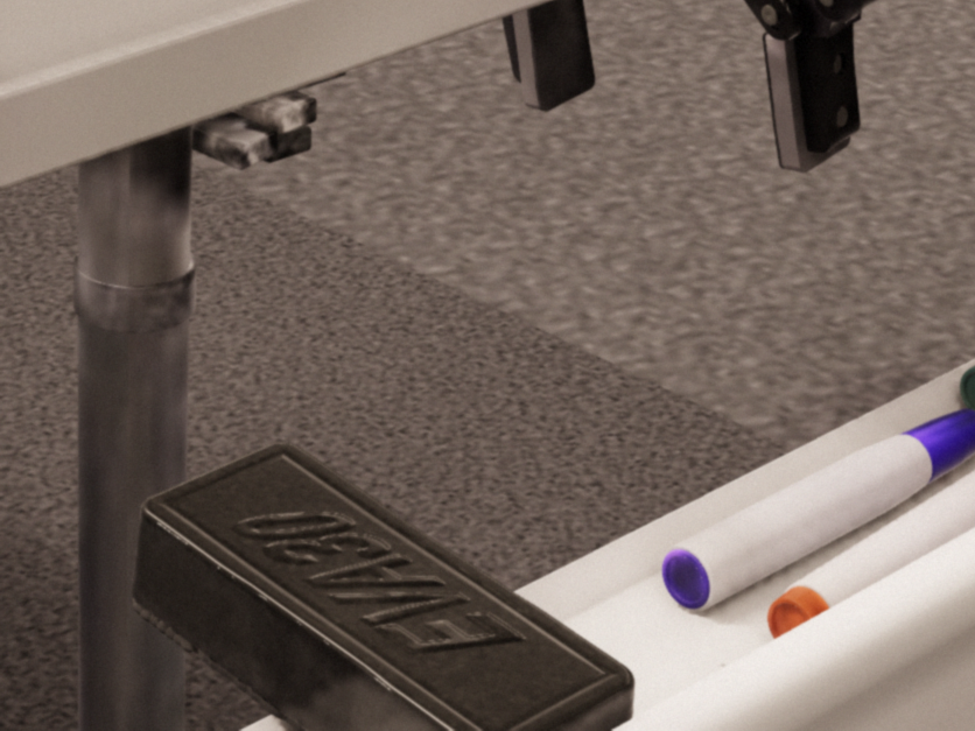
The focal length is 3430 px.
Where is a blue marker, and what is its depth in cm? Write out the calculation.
Position in the image: (728, 557)
Endpoints: (781, 490), (812, 551)
Apparent size = sqrt((812 - 781)^2 + (551 - 490)^2) = 68 px
Real size ≈ 1.8 cm
Distance = focal length * real size / apparent size = 3430 * 1.8 / 68 = 90.8 cm
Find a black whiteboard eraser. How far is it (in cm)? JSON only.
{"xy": [314, 554], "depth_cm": 80.9}
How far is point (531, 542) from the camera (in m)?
2.422
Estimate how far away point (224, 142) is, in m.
1.266
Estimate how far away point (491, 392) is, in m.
2.629
